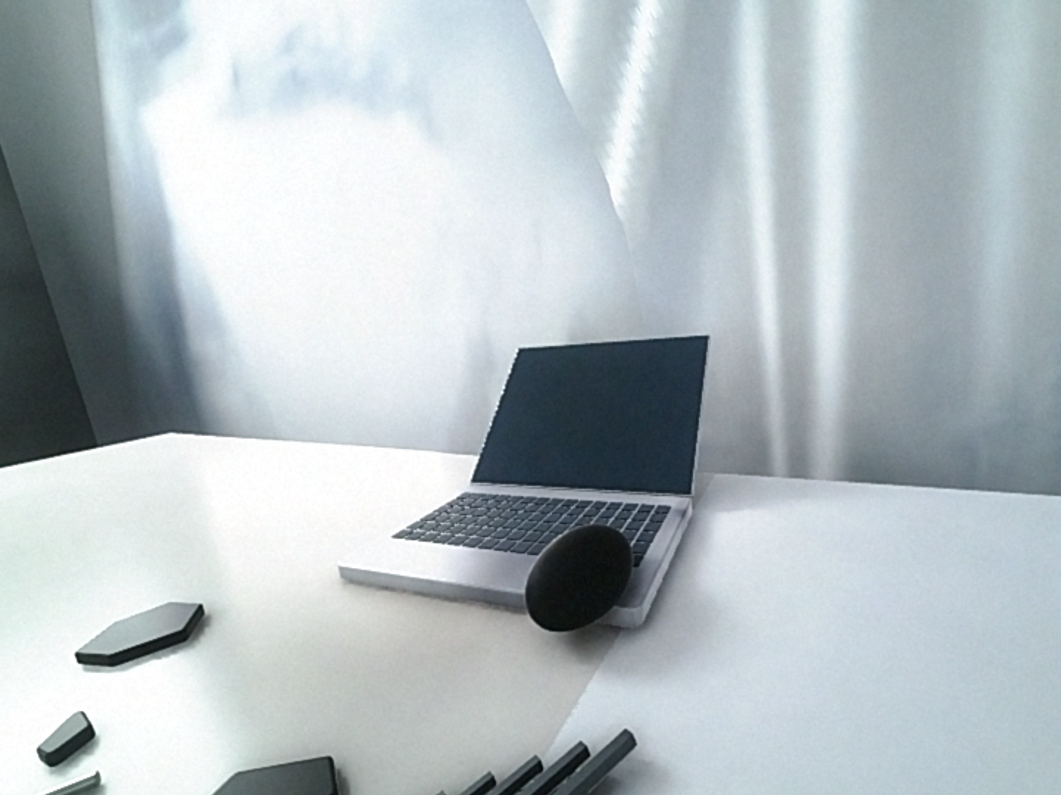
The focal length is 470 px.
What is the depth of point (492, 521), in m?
0.42
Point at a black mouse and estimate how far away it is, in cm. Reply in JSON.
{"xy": [584, 577], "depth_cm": 26.7}
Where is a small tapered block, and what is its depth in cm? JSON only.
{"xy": [78, 730], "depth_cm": 22.9}
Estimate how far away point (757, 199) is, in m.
0.58
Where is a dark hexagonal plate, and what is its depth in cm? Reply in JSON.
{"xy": [122, 648], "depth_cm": 29.0}
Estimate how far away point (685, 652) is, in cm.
25.6
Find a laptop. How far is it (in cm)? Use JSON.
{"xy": [551, 451], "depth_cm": 50.9}
